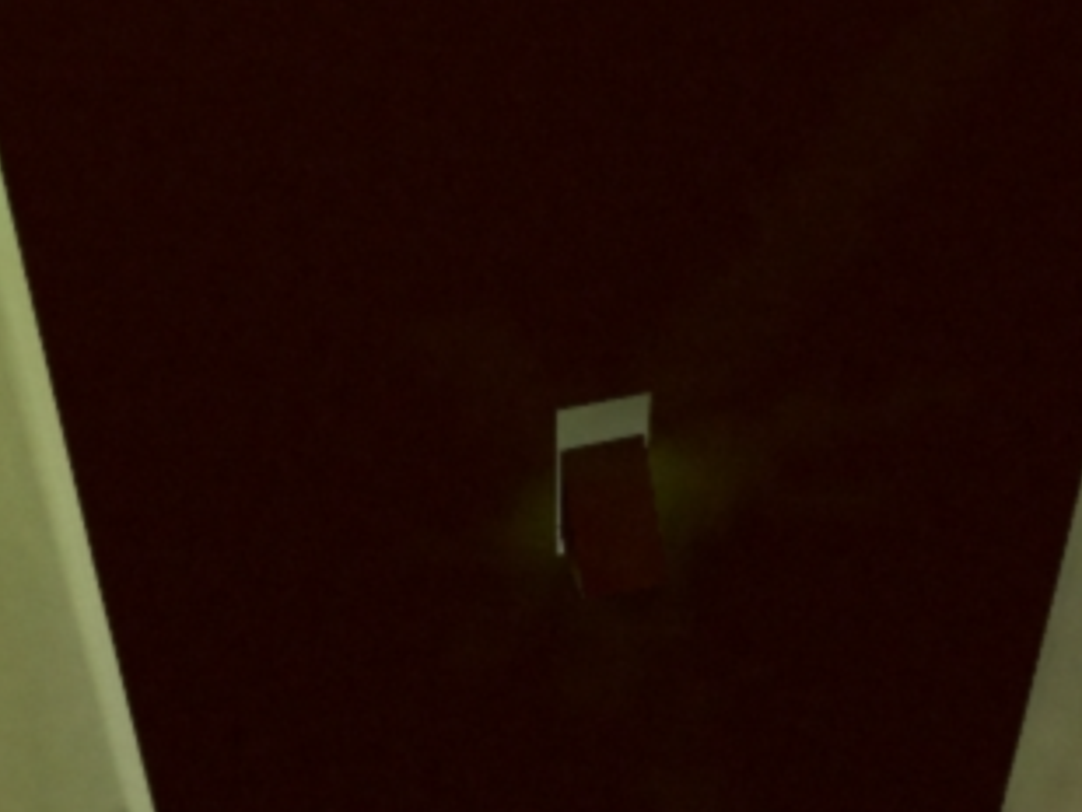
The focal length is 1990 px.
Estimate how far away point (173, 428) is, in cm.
13.9
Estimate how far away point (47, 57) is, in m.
0.118
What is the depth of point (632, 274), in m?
0.138
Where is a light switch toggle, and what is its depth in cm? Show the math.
Pixel: (632, 554)
Edges: (595, 441), (620, 591)
Size in pixels = sqrt((620 - 595)**2 + (591 - 441)**2) = 152 px
Real size ~ 1.2 cm
Distance = focal length * real size / size in pixels = 1990 * 1.2 / 152 = 15.7 cm
